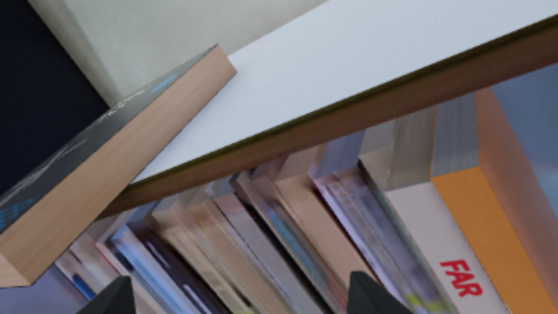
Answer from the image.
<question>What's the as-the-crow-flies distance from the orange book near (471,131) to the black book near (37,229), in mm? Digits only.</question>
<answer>227</answer>
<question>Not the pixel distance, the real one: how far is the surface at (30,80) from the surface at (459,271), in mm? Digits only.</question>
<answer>457</answer>
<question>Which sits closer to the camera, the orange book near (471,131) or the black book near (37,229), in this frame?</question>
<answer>black book</answer>
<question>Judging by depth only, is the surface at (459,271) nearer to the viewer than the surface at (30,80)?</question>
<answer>yes</answer>
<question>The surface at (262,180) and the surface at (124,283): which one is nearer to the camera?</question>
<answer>surface at (124,283)</answer>
